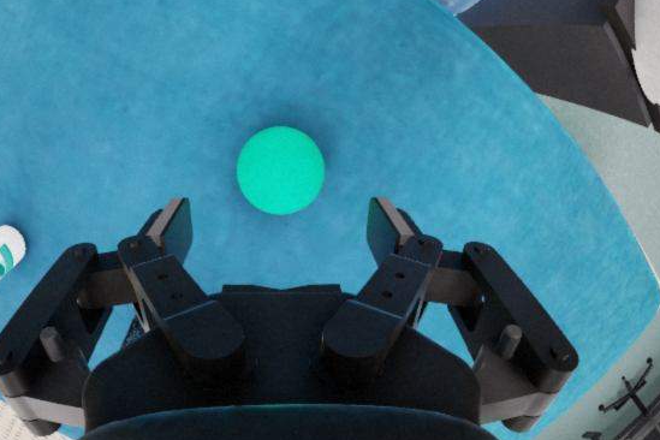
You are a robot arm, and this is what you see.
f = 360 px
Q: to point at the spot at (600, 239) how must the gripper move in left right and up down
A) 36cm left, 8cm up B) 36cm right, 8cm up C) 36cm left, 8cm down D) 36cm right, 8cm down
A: D) 36cm right, 8cm down
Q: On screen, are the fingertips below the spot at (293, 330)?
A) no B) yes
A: A) no
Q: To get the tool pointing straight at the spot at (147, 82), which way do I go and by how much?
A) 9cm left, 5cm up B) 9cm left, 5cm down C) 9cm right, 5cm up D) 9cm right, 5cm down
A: A) 9cm left, 5cm up
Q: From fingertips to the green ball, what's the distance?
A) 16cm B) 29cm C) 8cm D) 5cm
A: D) 5cm
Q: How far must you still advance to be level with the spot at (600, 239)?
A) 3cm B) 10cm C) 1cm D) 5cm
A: B) 10cm
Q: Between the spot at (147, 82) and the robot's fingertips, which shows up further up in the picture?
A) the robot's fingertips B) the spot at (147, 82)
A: B) the spot at (147, 82)
